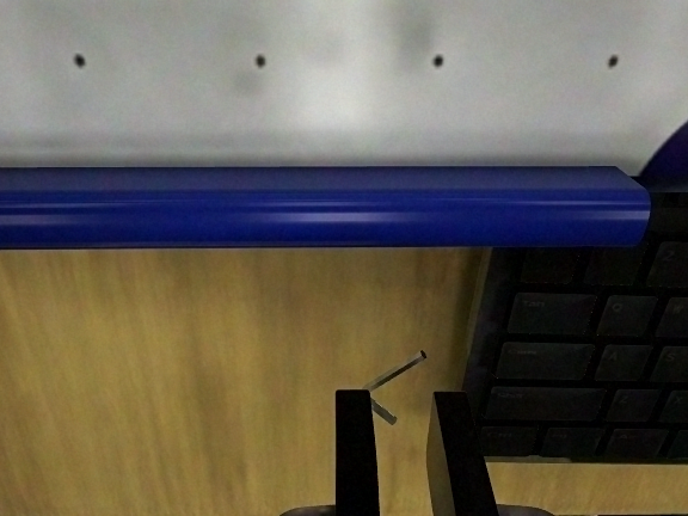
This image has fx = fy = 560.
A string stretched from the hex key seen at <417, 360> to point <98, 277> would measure 5 inches.
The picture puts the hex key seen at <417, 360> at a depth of 5 inches.
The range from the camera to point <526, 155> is 3 inches.
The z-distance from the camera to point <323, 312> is 8 inches.
